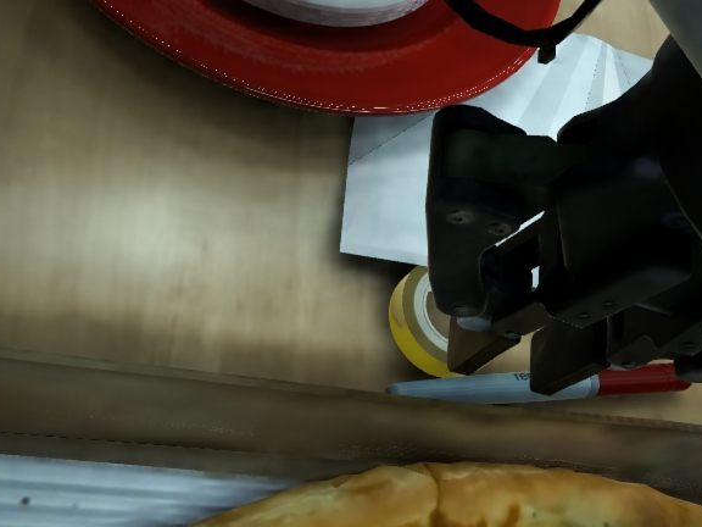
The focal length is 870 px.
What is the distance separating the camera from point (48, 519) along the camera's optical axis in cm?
25.1

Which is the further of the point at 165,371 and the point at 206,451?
the point at 206,451

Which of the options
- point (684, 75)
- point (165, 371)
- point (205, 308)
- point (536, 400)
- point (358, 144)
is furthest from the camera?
point (358, 144)

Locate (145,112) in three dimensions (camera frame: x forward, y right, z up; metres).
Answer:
(0.325, -0.076, 0.056)

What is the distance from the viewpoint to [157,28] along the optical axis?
31.2 centimetres

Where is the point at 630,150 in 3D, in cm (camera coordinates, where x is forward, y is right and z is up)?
(17.0, 5.5, 2.2)

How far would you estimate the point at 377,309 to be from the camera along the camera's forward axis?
1.071 feet

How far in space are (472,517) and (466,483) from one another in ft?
0.04

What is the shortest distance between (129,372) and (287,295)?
3.52 inches

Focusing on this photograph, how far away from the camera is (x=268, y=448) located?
28.4 cm

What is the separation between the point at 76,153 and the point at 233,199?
0.06 meters

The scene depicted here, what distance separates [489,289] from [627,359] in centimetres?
5.1

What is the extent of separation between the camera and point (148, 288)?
0.977ft

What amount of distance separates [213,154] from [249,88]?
0.03 meters

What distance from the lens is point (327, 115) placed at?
35.5cm

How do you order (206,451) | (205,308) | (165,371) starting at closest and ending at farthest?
1. (165,371)
2. (206,451)
3. (205,308)

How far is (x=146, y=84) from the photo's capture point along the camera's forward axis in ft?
1.08

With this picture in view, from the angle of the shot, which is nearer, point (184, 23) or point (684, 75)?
point (684, 75)

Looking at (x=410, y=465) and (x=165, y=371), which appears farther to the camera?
(x=410, y=465)

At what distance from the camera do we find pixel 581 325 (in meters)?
0.22

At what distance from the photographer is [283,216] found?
1.077 feet

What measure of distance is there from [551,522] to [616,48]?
0.26 meters

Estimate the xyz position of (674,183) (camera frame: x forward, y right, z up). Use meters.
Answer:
(0.160, 0.060, 0.015)
